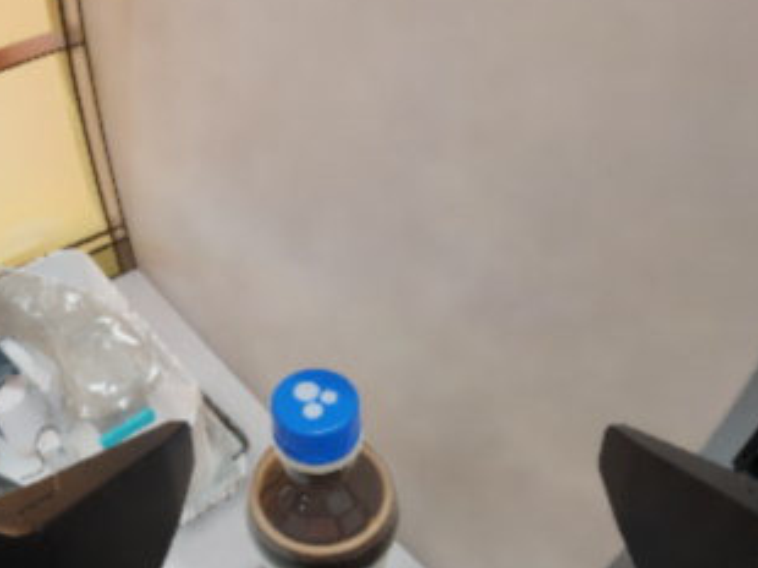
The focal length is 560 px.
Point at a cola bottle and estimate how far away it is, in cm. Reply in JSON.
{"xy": [328, 559], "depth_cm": 19.9}
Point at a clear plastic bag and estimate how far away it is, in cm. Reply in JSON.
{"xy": [106, 385], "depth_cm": 38.7}
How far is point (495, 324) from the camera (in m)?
0.213
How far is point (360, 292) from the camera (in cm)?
27.8
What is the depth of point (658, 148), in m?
0.128
